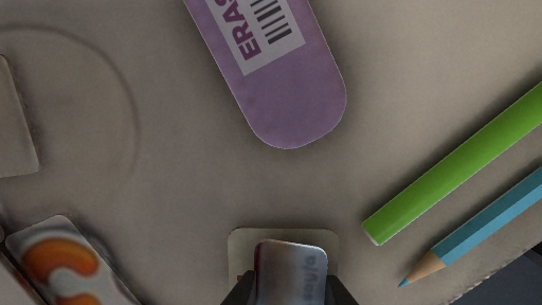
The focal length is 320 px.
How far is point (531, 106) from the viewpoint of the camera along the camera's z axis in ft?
0.29

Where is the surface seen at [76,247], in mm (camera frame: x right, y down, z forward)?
(-68, 33, 111)

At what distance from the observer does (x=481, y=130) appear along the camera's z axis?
0.314ft

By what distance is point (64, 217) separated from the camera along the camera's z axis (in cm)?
10.9

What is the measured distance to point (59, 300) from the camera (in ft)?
0.38

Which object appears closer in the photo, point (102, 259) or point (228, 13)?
point (228, 13)

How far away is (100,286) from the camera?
0.373 feet

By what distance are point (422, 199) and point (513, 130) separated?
3.2cm

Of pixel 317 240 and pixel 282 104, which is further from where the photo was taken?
pixel 317 240

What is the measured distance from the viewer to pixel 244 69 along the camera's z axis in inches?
3.25

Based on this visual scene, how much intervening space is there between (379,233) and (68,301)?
11.3 cm

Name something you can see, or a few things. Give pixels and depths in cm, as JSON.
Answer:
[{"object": "green marker", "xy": [454, 176], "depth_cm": 9.4}, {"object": "purple eraser", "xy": [245, 46], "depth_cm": 8.1}, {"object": "light blue pencil", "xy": [502, 210], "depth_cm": 9.9}]

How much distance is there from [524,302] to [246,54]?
1.09m

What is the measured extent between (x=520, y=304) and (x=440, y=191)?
1.03 meters

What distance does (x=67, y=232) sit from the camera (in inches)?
4.32

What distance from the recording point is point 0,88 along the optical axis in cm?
10.0

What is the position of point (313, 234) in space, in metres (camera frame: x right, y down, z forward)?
(0.014, 0.028, 0.106)
